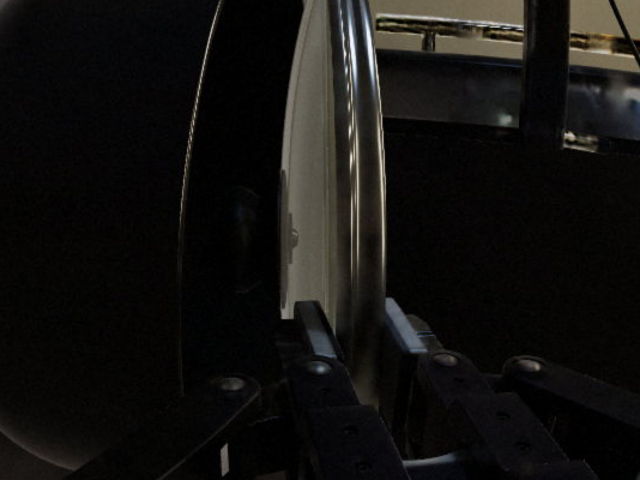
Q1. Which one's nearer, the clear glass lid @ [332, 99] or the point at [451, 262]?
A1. The clear glass lid @ [332, 99]

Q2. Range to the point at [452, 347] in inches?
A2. 22.9 inches

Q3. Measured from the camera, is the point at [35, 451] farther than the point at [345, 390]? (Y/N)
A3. Y

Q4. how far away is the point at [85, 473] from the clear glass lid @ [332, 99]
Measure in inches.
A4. 4.2 inches

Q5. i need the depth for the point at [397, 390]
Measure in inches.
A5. 5.5 inches

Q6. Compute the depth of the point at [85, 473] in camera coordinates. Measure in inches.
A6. 3.4 inches

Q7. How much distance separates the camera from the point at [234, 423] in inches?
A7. 4.2 inches

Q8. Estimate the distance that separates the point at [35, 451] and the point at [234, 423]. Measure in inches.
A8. 5.6 inches

